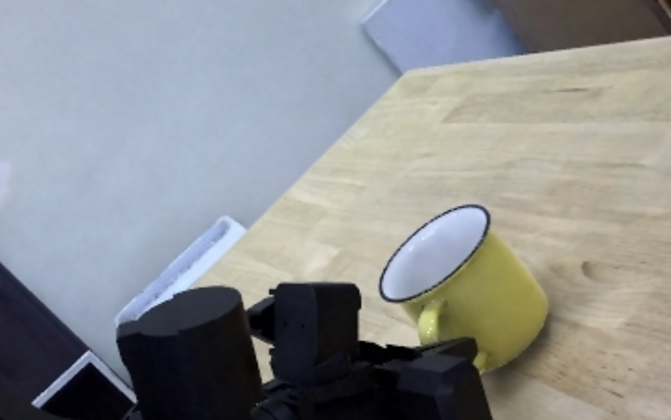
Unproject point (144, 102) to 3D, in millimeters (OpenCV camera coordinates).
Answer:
(-450, -254, 2221)

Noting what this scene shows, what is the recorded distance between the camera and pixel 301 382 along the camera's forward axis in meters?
0.54

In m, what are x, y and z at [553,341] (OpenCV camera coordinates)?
(0.149, 0.090, 0.651)

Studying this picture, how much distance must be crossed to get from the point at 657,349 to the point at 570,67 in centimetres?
48.2

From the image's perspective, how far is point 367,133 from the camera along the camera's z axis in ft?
4.24

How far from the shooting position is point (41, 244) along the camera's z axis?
2164 mm

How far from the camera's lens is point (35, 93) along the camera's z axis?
2.13 m

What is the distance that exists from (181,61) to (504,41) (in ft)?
2.82

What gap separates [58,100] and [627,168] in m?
1.65

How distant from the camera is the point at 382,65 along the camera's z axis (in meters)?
2.44

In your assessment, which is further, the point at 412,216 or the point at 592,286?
the point at 412,216

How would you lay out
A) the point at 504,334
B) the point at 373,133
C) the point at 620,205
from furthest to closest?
1. the point at 373,133
2. the point at 620,205
3. the point at 504,334

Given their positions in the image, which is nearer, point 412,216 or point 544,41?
point 412,216

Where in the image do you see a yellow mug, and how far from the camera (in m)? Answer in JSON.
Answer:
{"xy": [478, 293], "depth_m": 0.640}

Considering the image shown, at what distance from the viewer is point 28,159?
84.09 inches

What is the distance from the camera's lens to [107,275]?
87.64 inches

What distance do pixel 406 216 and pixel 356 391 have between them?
1.526 ft

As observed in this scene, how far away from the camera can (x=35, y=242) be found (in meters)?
2.16
